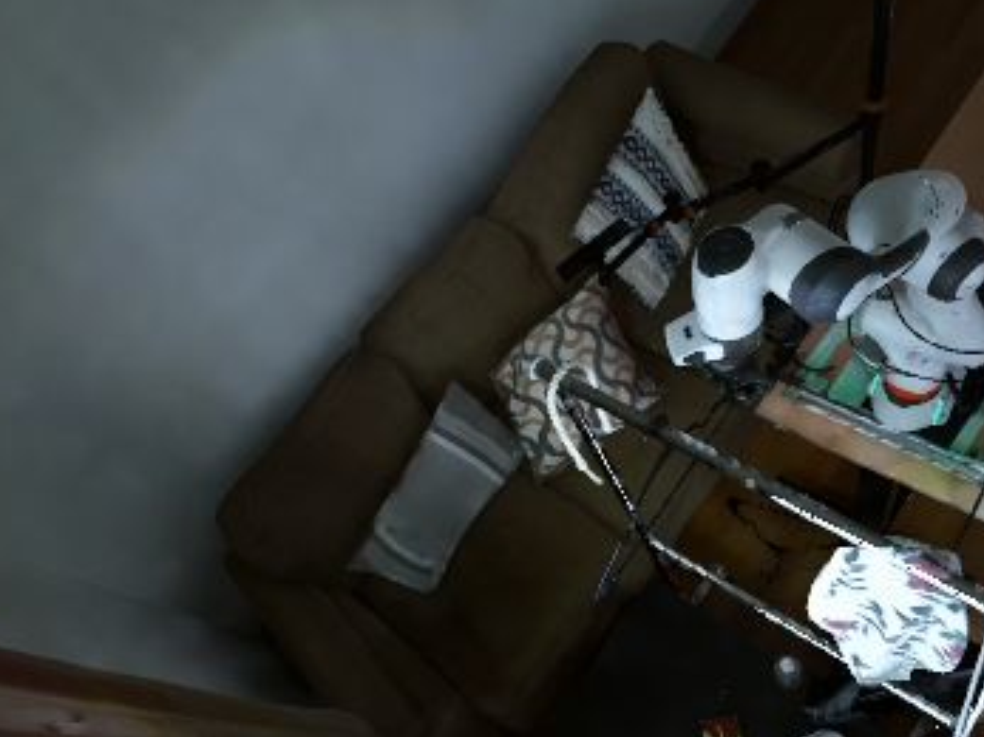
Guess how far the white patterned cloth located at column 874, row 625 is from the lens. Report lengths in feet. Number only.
3.2
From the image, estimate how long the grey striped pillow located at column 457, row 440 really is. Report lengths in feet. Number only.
1.9
